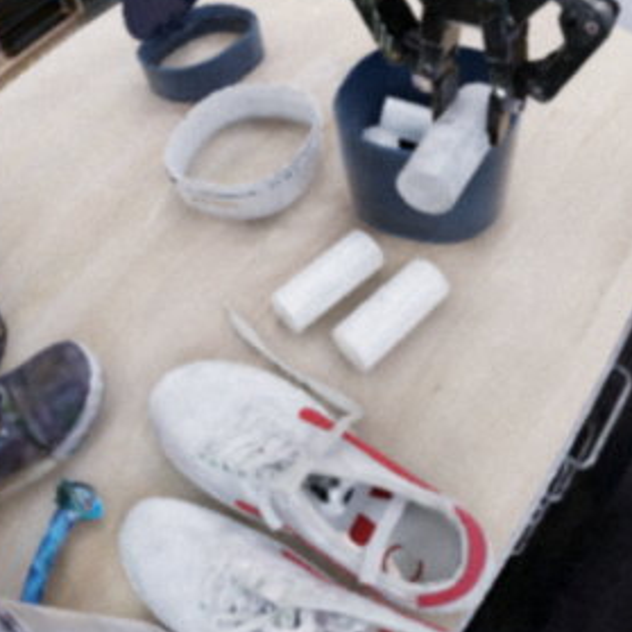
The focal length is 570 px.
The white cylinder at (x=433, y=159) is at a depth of 27.4 centimetres.
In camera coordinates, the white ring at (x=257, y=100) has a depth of 52.3 centimetres.
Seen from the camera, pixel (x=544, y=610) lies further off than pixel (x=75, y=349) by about 59.1 centimetres.
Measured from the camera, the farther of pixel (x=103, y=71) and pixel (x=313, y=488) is pixel (x=103, y=71).
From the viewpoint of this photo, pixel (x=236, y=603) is 27.3 centimetres away.
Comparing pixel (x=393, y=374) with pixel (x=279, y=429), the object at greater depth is pixel (x=393, y=374).
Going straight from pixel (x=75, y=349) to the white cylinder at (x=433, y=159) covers 27.7 centimetres.
